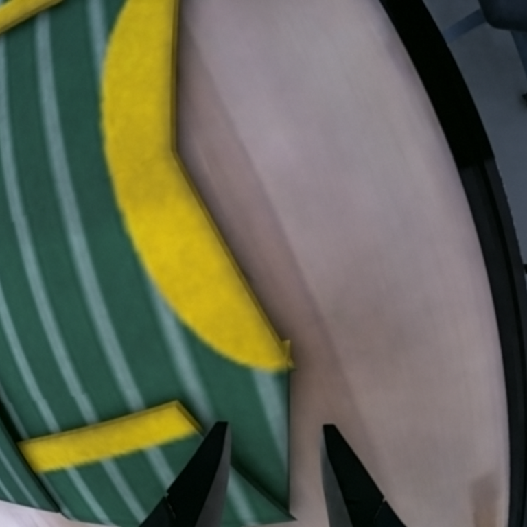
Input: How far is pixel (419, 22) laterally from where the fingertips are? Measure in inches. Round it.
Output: Should be 2 inches to the right.
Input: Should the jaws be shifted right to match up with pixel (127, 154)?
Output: No.
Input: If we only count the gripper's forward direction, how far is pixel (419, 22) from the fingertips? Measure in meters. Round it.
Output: Approximately 0.06 meters.
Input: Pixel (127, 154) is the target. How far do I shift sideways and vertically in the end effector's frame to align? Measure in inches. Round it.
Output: Move 2 inches to the left and 3 inches up.
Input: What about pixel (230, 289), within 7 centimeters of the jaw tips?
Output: Yes.
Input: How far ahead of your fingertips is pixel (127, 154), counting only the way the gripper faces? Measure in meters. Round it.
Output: 0.04 meters.
